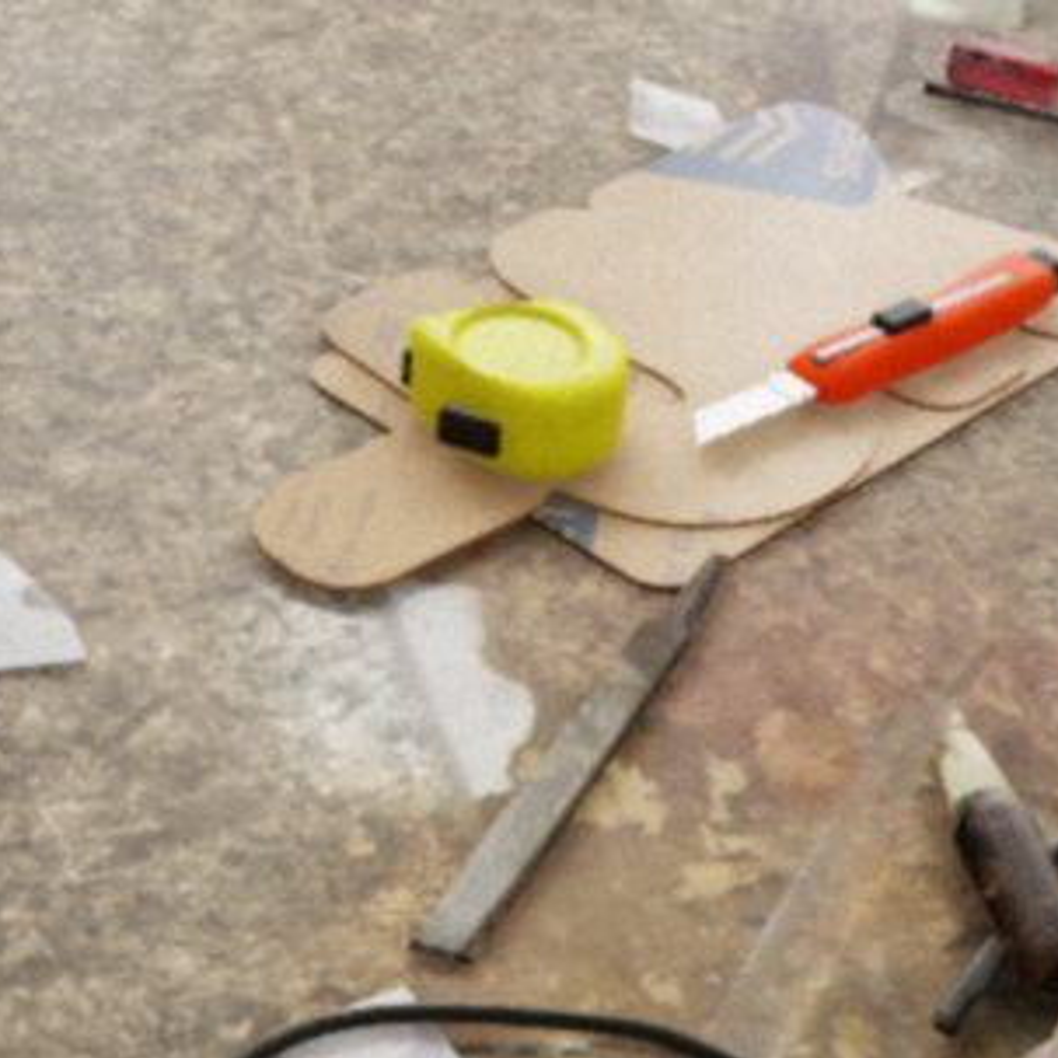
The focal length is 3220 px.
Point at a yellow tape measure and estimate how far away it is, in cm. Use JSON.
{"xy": [535, 406], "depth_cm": 121.9}
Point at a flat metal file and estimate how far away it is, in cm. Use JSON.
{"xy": [504, 878], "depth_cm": 106.9}
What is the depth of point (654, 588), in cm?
120.6
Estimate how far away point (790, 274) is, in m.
1.381
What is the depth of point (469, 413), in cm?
123.1
